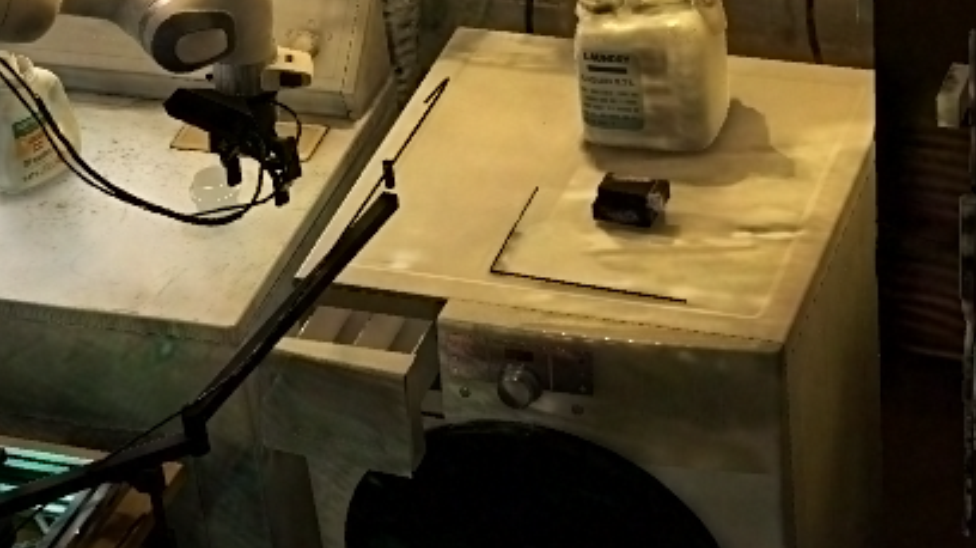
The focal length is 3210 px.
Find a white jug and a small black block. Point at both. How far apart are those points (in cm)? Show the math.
White jug: pixel (637, 96), depth ≈ 442.9 cm
Small black block: pixel (618, 197), depth ≈ 431.3 cm
Gap across the image ≈ 14.2 cm
Depth gap = 442.9 - 431.3 = 11.6 cm
Distance = √(gap across the image² + depth gap²) = √(14.2² + 11.6²) = 18.3 cm
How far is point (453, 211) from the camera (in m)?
4.397
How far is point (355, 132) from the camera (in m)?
4.732
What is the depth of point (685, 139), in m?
4.451
